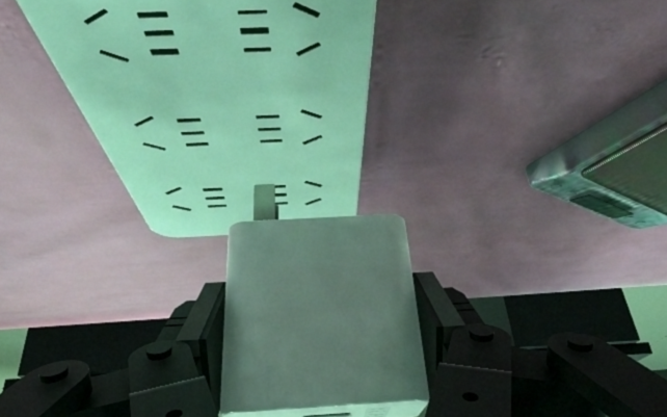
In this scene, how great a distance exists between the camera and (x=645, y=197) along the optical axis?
26.5 centimetres

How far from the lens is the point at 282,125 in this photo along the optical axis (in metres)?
0.185

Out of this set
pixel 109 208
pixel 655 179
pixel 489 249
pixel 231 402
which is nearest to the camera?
pixel 231 402

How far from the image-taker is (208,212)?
0.231m

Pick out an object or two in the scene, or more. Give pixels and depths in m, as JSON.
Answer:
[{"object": "digital kitchen scale", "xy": [635, 165], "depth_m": 0.240}, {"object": "white power adapter", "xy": [359, 355], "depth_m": 0.132}]

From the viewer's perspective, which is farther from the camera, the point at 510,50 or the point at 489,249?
the point at 489,249

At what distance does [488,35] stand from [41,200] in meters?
0.219

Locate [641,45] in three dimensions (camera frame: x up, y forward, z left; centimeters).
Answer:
(6.2, 20.3, -11.6)

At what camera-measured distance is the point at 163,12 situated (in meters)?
0.143

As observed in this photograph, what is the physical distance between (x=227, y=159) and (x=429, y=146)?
9.8cm

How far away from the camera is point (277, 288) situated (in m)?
0.141

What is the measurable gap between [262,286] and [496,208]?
0.198 metres

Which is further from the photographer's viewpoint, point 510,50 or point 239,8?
point 510,50

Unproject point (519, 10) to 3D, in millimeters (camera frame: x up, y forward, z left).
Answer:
(68, 185, -64)

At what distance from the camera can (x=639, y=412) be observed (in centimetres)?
8.6

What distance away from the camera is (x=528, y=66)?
0.684 feet

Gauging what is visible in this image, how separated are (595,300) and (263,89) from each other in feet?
1.825

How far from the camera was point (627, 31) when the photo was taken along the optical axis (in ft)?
0.644
